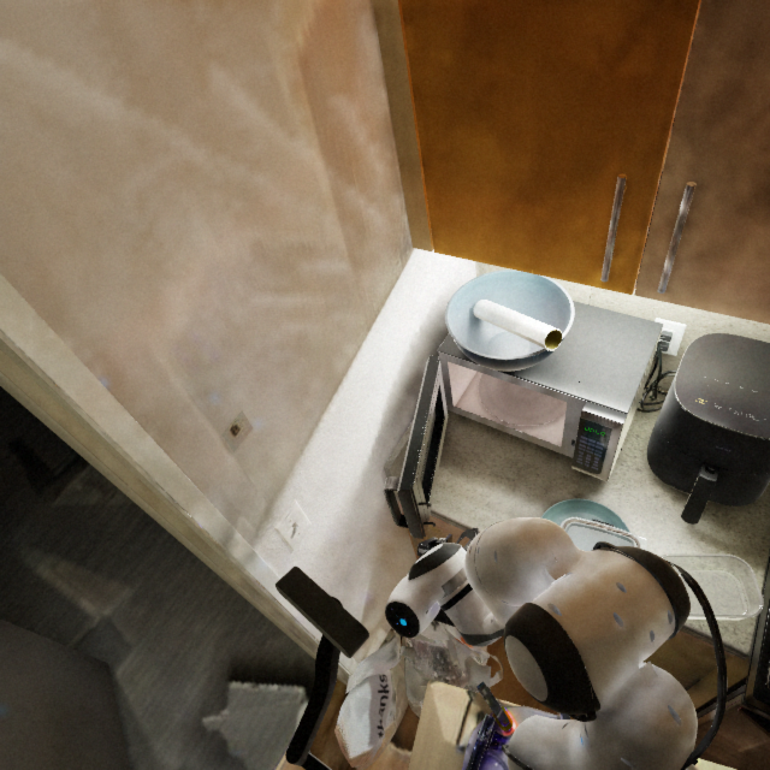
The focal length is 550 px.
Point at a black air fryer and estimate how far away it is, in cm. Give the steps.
Location: (718, 414)
Opposite edges: (708, 334), (708, 501)
Size in the image = 501 − 334 = 167 px
Physical size ≈ 37.7 cm
Distance from the camera = focal length × physical size ÷ size in the image = 550 × 37.7 ÷ 167 = 124.2 cm
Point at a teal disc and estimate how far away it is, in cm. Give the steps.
Location: (598, 510)
Opposite edges: (546, 510), (619, 516)
Size in the image = √((619 − 546)² + (516 − 510)²) = 73 px
Physical size ≈ 17.0 cm
Distance from the camera = focal length × physical size ÷ size in the image = 550 × 17.0 ÷ 73 = 128.1 cm
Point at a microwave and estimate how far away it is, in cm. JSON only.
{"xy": [590, 377], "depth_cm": 127.8}
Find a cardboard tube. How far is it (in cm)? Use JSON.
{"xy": [489, 312], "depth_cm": 133.0}
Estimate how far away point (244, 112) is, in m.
0.70
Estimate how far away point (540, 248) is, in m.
1.03
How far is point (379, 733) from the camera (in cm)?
167.7
